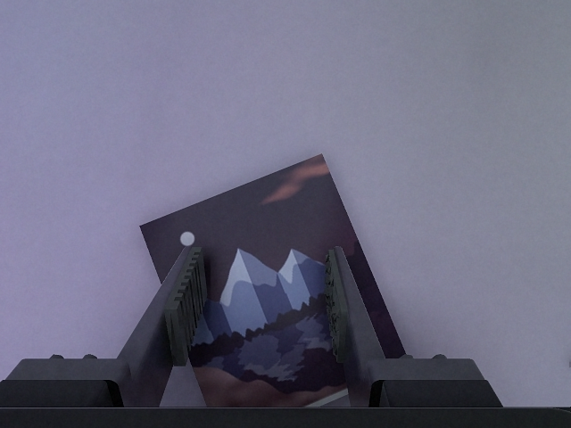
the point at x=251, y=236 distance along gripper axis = 19 millimeters
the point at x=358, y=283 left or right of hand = right
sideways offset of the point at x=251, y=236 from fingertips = 7 millimeters left
